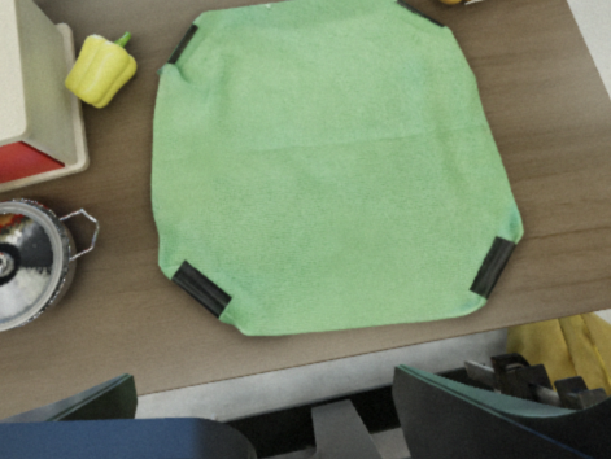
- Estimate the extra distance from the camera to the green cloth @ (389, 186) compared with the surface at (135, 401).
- about 283 mm
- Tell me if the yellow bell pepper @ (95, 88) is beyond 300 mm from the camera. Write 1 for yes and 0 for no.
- 1
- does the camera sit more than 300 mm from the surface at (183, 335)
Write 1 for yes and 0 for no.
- 1
